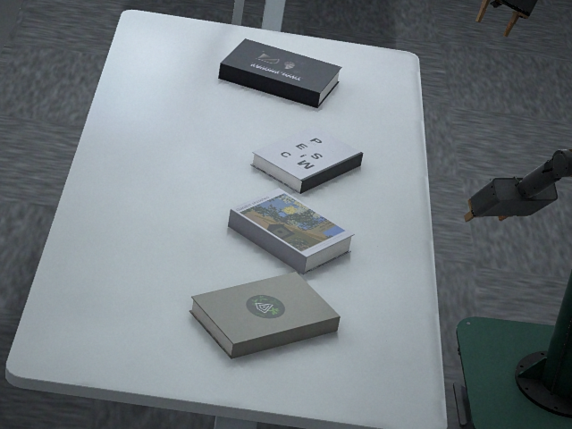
Q1. Which is at less depth: the white lettered book at 289,157 or the grey book at 240,310?
A1. the grey book

Q2. From this vantage point, how far off is the spot at 424,407? Round it.
A2. 2.8 metres

Q3. Would you say the black book at 264,69 is behind the picture cover book at 304,253, depth-wise, from the camera's view? True or false?
A3. true

Q4. From the camera, how far is the spot at 445,248? Round it.
A4. 4.6 metres

Q5. Is the spot at 281,320 in front of the spot at 248,156, as seen from the camera? True or false?
A5. true

Q6. Estimate how far from the lens the spot at 291,273 is. Round it.
A6. 3.0 metres

Q7. quick check: the spot at 484,370 or the spot at 65,315 closer to cam?
A7. the spot at 65,315

Q8. Roughly how far is the black book at 264,69 from the picture cover book at 304,253 in the actual scene? Round it.
A8. 0.8 metres

